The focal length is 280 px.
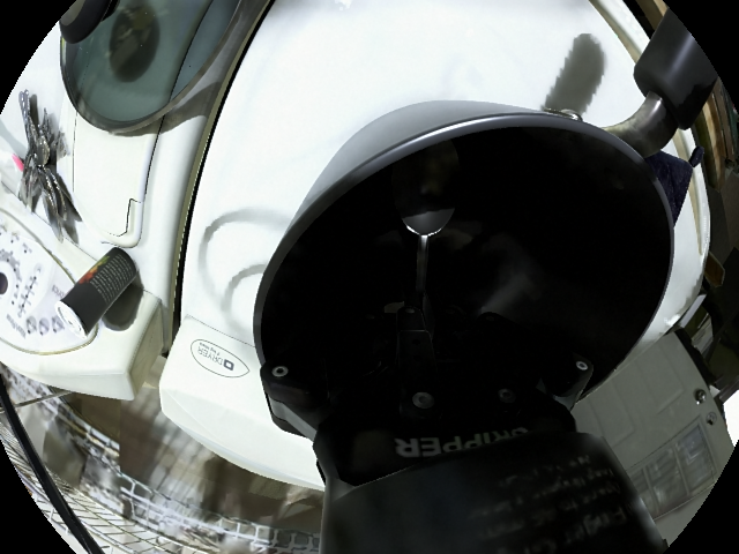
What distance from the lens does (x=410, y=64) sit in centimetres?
12.3

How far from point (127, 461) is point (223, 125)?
2.338 ft

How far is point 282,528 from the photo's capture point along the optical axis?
417 millimetres

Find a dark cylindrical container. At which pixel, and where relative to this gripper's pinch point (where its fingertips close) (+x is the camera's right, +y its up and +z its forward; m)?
(99, 282), offset (-0.264, 0.006, -0.007)

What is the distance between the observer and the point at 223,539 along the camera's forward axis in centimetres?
33.9

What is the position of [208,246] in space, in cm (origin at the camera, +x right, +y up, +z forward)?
(-13.2, 2.5, 20.1)

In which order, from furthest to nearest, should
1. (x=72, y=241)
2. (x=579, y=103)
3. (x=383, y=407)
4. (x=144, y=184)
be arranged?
1. (x=72, y=241)
2. (x=144, y=184)
3. (x=579, y=103)
4. (x=383, y=407)

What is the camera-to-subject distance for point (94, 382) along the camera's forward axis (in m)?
0.178

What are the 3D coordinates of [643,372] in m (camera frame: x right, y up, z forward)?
(1.617, -0.562, 0.995)

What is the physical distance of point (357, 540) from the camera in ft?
0.100

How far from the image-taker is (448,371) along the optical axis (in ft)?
0.292

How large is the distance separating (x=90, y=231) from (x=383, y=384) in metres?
0.314

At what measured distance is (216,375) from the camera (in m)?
0.248

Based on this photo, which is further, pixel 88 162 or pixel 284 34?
pixel 88 162

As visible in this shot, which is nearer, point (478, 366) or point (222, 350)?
point (478, 366)

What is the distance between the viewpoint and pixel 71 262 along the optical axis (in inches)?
7.30

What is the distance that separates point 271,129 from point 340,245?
0.092 m

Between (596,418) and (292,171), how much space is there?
71.67 inches

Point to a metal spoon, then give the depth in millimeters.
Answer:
(422, 185), 145 millimeters
